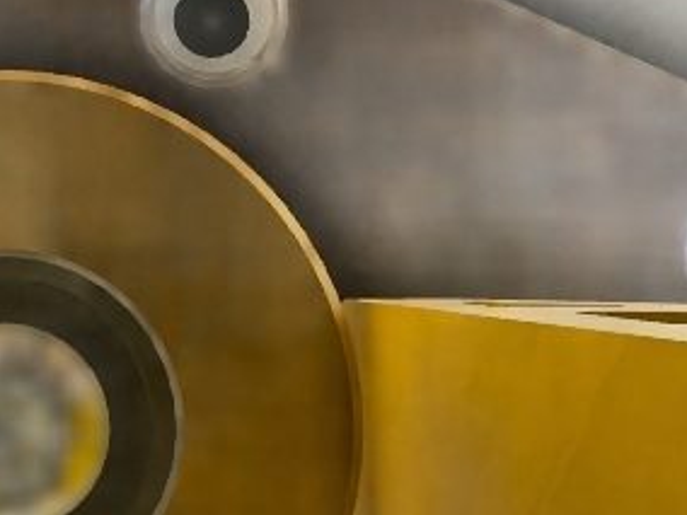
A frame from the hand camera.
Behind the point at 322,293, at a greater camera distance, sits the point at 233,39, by 21 millimeters.
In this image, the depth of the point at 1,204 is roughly 69 millimeters.
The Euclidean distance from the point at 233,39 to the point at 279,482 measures 31 millimeters.
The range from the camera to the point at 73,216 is 69 millimeters.
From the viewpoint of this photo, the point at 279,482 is 70 millimeters away.
